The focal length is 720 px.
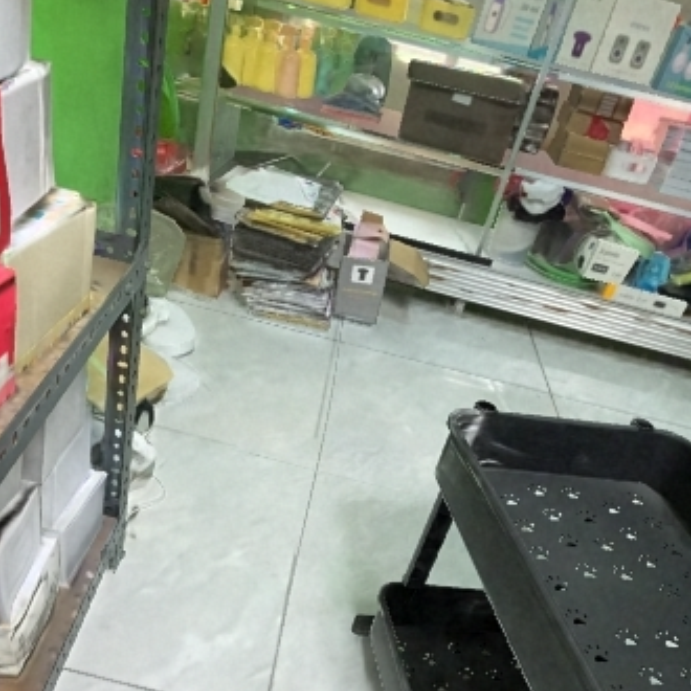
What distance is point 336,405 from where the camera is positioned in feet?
5.56

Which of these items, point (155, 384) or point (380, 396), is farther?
point (380, 396)

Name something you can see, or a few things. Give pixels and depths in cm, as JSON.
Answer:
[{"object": "display shelving", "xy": [453, 250], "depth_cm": 227.9}]

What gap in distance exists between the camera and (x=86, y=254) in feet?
2.32

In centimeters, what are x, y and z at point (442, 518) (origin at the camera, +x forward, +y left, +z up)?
(100.9, -13.7, -24.7)

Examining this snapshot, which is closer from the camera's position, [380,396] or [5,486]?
[5,486]

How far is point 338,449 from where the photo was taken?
5.022 ft

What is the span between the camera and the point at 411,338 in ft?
7.03

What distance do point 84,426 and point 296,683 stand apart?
0.47 meters

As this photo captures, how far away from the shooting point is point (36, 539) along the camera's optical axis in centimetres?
80.1

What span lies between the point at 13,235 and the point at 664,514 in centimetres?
84.3

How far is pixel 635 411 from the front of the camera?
2.06 metres

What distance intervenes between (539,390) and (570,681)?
4.913ft

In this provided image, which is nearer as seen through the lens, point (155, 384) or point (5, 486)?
point (5, 486)

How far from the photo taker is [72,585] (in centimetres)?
91.4

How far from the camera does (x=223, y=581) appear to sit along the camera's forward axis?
1.10 m

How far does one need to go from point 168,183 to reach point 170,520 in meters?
1.11

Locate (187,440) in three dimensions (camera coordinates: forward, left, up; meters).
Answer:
(1.423, 0.322, -0.195)
